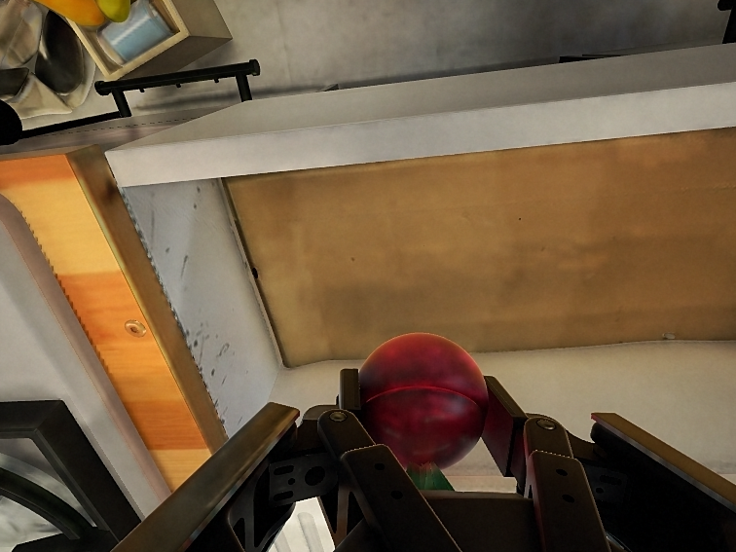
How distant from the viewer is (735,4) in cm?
33.4

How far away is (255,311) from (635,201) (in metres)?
0.214

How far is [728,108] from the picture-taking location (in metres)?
0.108

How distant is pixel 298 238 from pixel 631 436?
0.172 metres

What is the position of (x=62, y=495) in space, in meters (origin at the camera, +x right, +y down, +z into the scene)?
(-0.135, 0.097, 0.174)

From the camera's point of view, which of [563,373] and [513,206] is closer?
[513,206]

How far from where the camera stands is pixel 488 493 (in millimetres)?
94

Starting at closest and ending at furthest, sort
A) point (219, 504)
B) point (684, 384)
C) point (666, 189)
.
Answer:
point (219, 504)
point (666, 189)
point (684, 384)

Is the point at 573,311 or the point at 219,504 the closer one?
the point at 219,504

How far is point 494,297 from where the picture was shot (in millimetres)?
236

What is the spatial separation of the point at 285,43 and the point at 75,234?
1.828 ft

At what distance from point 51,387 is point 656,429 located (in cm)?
26.6

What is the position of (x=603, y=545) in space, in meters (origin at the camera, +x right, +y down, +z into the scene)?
(0.043, 0.049, 0.072)

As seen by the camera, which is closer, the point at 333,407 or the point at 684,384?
the point at 333,407

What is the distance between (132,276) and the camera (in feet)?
0.444

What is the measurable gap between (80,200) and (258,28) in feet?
1.852

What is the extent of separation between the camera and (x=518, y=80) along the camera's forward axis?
169 millimetres

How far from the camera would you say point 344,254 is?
225mm

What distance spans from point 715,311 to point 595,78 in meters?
0.178

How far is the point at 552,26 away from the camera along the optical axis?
21.42 inches

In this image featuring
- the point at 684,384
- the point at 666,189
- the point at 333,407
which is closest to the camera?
the point at 333,407

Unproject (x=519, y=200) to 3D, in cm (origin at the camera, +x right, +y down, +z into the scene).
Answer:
(7.8, -3.9, 20.4)

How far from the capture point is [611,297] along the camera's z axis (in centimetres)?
23.2
